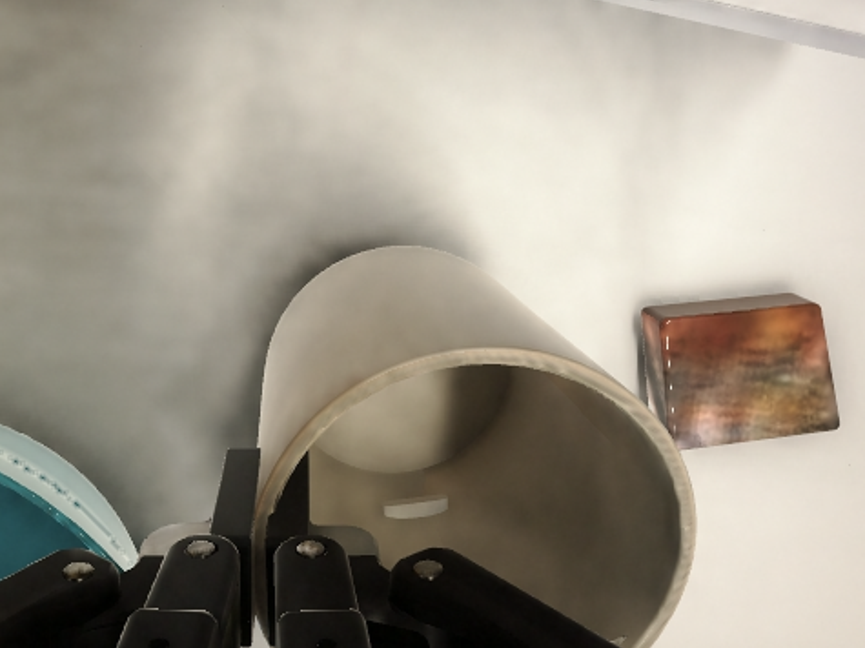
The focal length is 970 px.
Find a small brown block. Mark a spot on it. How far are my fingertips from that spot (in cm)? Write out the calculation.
Where the fingertips would meet: pixel (268, 493), depth ≈ 20.1 cm
Small brown block: pixel (782, 392), depth ≈ 26.5 cm
Forward = object depth - fingertip depth = 26.5 - 20.1 = 6.4 cm
Right of the fingertips ≈ 13.8 cm
Down from the fingertips ≈ -1.5 cm
Distance = sqrt(forward^2 + right^2 + down^2) = sqrt(6.4^2 + 13.8^2 + (-1.5)^2) = 15.3 cm
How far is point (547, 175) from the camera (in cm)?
26.2
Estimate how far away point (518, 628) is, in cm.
13.5
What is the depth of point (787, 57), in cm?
25.3
